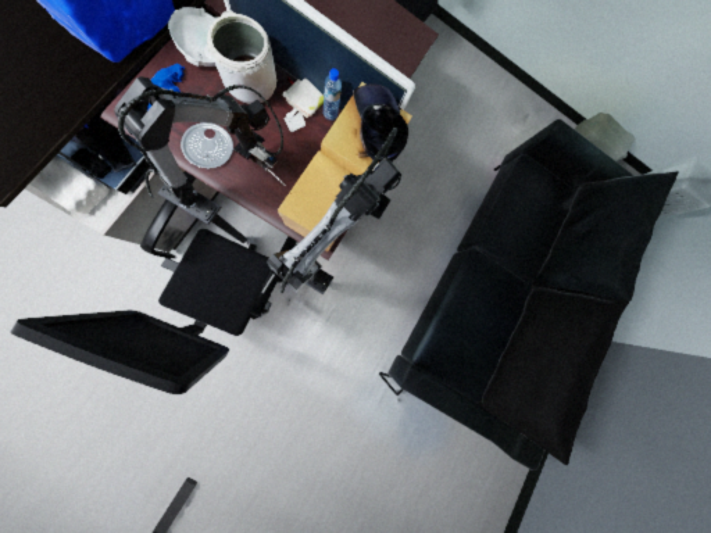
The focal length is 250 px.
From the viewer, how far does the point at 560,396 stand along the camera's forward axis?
1.144 meters

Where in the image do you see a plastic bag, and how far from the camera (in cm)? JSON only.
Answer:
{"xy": [67, 186], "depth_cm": 97.9}

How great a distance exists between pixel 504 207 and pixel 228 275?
1688 mm

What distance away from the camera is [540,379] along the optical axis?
121.8 centimetres

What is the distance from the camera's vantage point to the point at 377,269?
1832 mm

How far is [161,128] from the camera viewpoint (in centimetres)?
59.4

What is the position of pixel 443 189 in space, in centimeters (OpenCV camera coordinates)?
(70.1, -61.3, 198.7)

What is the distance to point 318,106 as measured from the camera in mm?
1078

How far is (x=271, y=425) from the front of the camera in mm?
1615

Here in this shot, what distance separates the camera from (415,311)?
1.851m

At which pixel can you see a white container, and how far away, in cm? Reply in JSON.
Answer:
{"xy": [231, 42], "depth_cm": 94.9}

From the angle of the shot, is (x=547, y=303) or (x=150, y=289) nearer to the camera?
(x=547, y=303)

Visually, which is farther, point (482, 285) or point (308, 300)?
point (308, 300)

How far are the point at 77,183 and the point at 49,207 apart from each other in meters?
0.949

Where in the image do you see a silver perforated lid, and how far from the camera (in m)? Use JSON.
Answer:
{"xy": [190, 138], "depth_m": 0.992}

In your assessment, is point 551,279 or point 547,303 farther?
point 551,279

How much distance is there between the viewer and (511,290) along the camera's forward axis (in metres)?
1.552

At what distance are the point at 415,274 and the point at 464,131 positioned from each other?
127.7 centimetres

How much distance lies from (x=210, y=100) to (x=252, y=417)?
5.620ft

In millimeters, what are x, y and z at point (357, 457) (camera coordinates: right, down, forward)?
(14, 1288, 1684)
